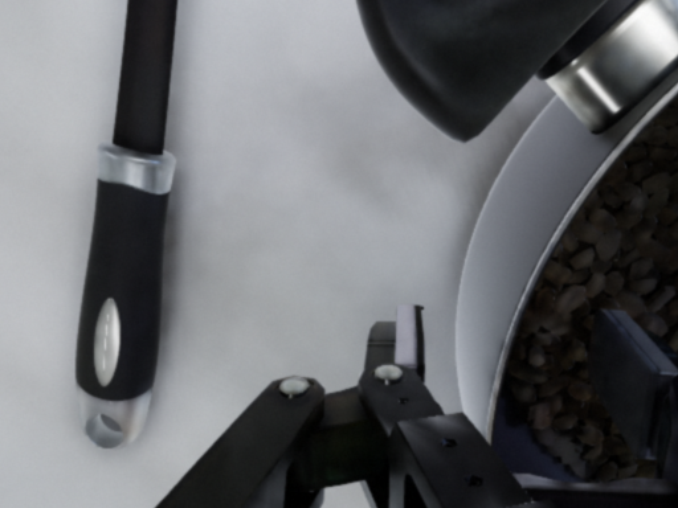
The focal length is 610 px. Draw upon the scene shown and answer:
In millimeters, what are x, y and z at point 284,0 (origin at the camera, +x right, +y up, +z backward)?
(-18, 87, -210)

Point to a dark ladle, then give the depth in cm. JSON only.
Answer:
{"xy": [138, 245], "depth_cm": 21.1}

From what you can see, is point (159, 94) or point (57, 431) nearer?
point (159, 94)

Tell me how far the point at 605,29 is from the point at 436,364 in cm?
16.2

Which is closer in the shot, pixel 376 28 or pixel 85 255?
pixel 376 28

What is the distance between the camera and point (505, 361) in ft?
0.428

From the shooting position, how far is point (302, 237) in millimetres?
236

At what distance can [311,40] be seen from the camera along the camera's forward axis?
0.701ft

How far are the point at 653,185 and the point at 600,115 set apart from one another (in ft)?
0.329

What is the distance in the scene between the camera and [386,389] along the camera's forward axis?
0.116 metres

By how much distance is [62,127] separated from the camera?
23.0 centimetres

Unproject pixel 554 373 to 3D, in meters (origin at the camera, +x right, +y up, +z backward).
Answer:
(0.085, -0.047, -0.234)

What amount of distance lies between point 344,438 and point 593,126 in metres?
0.083

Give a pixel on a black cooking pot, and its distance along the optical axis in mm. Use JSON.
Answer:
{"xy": [563, 19], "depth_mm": 108}

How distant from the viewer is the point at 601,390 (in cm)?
15.2

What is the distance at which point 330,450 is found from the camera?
0.116 metres

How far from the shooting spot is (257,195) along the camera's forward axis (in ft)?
0.761

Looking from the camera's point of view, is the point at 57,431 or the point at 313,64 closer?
the point at 313,64

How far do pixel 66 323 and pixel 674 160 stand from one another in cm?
24.3
